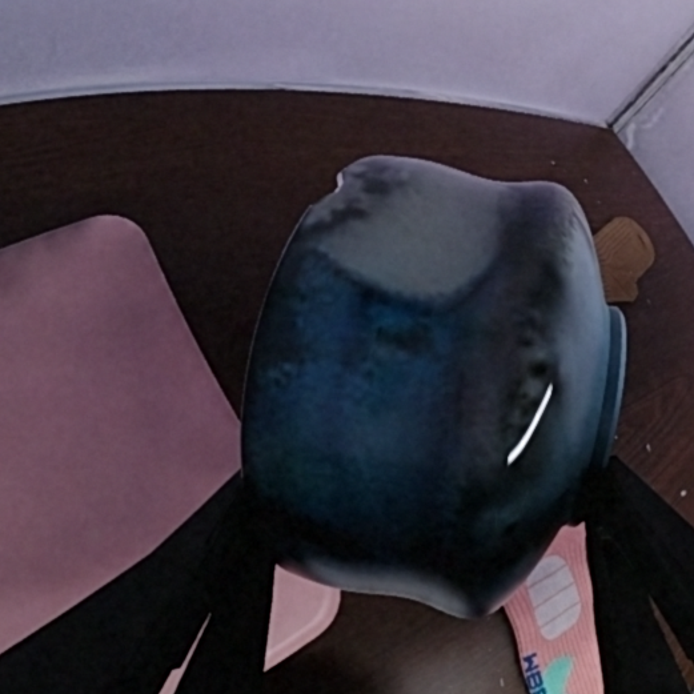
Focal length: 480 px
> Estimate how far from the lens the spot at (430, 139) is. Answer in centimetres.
Roughly 46.5 cm from the viewpoint.
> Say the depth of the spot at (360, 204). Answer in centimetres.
About 8.2 cm.
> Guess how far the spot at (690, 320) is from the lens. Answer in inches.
Close to 20.0 in.
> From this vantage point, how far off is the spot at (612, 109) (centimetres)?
Depth: 69.6 cm.
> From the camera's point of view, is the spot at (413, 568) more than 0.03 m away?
Yep.
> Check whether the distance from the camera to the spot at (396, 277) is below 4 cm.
Nope.
